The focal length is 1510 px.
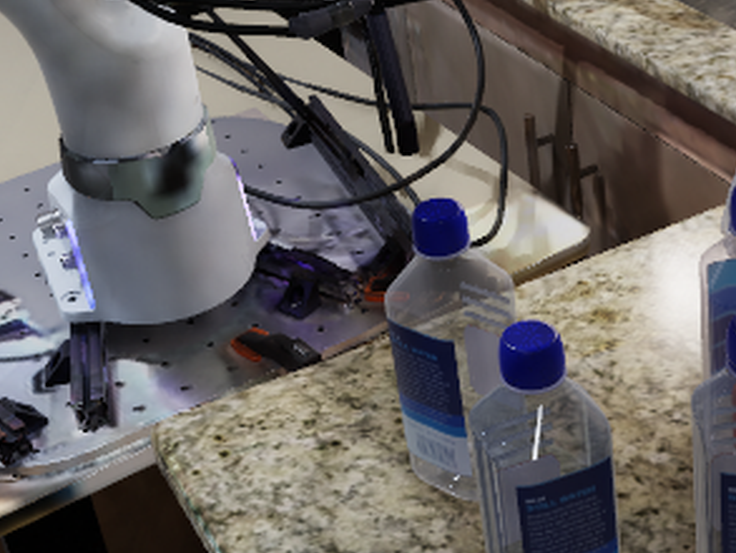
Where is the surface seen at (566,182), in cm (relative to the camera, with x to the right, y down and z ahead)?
(21.9, -10.4, 166.3)

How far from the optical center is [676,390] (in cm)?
94.9

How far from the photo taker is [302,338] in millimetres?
1204

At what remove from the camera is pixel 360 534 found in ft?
2.89

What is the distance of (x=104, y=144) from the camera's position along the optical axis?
112.0 cm

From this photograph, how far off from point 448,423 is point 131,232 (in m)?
0.39

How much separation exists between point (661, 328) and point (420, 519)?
0.760 ft

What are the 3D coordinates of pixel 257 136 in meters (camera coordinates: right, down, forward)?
(-0.110, -0.139, 1.505)

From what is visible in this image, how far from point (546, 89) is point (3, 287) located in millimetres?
630

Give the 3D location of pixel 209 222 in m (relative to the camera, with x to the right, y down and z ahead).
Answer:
(-0.124, -0.042, 1.182)

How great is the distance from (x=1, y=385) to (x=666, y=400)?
546 millimetres

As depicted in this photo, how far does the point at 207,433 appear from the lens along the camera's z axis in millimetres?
980

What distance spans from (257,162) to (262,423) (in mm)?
524

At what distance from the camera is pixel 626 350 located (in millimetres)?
991

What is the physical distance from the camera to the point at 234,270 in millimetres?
1209

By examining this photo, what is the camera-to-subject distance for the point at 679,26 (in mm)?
1398

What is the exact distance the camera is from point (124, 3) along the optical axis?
110.4cm
